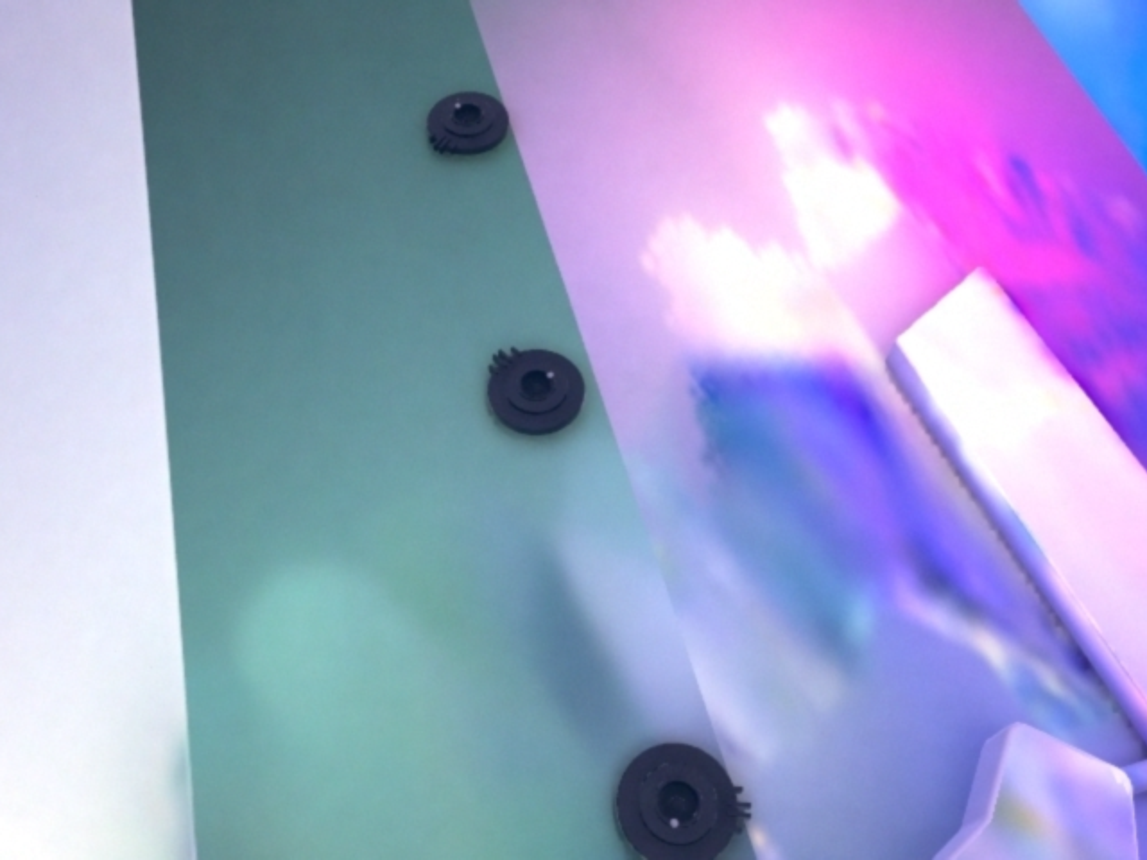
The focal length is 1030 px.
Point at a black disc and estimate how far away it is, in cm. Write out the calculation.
Position in the image: (660, 805)
Edge pixels: (616, 801), (740, 801)
Span in pixels = 740 - 616 = 124 px
Real span ~ 5.5 cm
Depth = focal length * real span / span in pixels = 1030 * 5.5 / 124 = 45.7 cm
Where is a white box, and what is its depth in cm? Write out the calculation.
Position in the image: (1063, 481)
Edge pixels: (1017, 555), (1143, 468)
Span in pixels = sqrt((1143 - 1017)**2 + (555 - 468)**2) = 153 px
Real span ~ 8.0 cm
Depth = focal length * real span / span in pixels = 1030 * 8.0 / 153 = 53.9 cm
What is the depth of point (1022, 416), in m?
0.55
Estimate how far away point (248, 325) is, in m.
0.60
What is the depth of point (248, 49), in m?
0.73
